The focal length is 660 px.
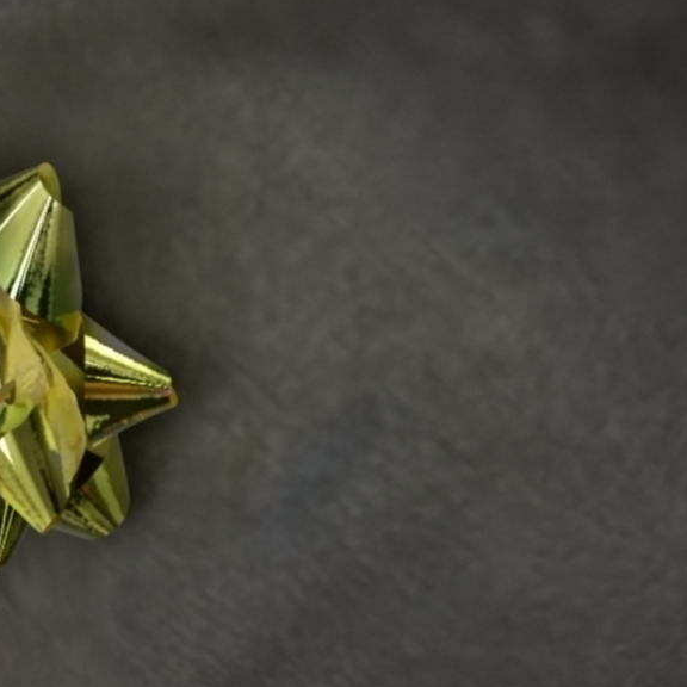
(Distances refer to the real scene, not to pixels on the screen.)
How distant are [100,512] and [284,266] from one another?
0.153ft

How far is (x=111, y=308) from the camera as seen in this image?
10.0 cm

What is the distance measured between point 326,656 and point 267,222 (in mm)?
76

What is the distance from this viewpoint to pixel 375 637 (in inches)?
4.26

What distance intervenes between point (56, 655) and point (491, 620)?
0.09 metres

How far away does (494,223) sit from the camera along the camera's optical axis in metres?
0.09

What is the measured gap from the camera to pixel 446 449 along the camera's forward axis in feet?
0.32

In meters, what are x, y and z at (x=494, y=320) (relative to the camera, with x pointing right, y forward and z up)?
(0.021, 0.090, 0.003)

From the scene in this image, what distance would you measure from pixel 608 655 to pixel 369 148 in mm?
94

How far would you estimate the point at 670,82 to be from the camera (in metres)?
0.08

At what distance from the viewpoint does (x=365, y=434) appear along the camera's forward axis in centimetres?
9.7

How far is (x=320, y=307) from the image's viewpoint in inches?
3.70

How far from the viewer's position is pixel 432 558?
10.2 cm

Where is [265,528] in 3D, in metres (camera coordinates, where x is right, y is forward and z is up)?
(-0.013, 0.104, -0.030)

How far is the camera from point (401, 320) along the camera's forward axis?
0.301ft

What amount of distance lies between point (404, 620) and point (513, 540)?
0.081ft

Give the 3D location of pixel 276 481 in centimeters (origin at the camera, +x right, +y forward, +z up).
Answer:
(-1.1, 10.0, -2.1)
